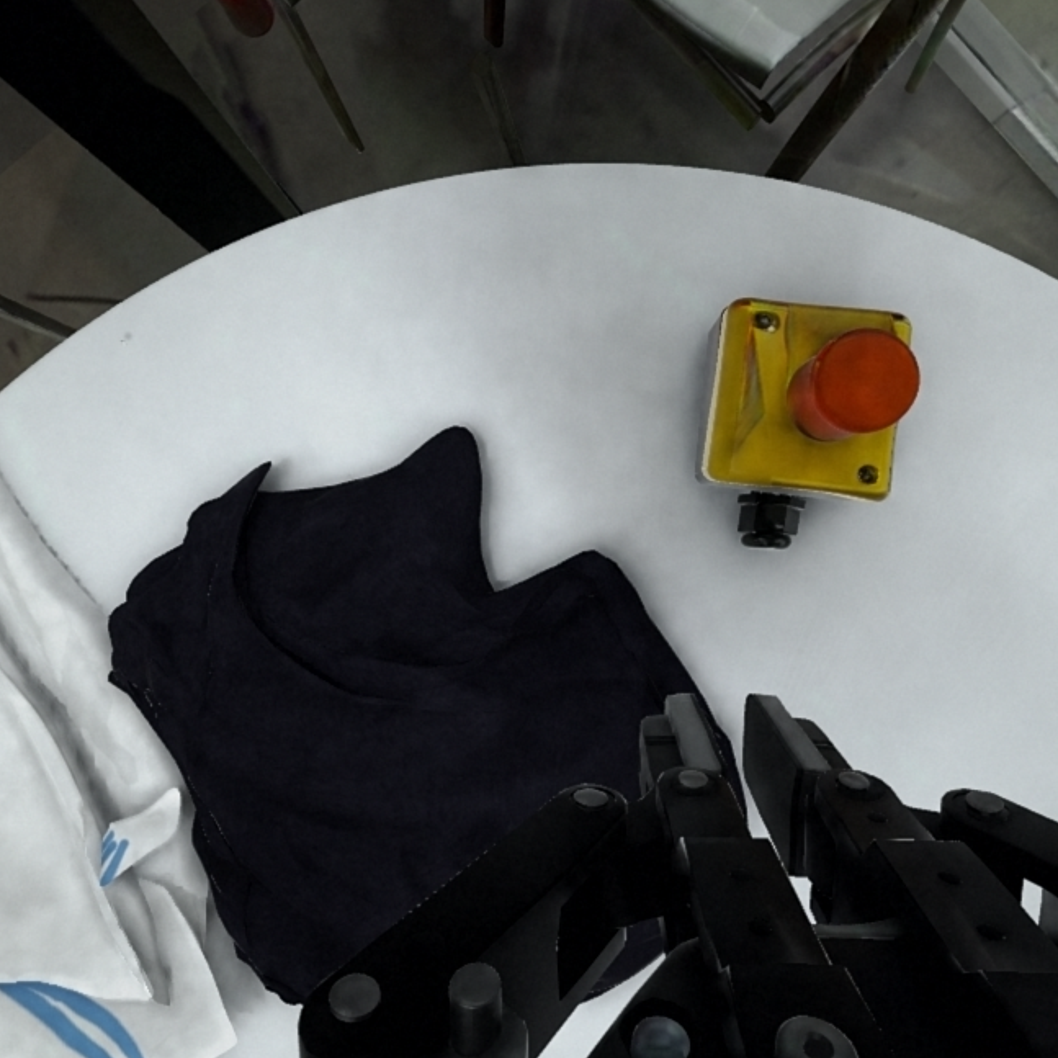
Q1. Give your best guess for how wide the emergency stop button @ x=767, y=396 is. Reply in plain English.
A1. I'd say 0.082 metres.

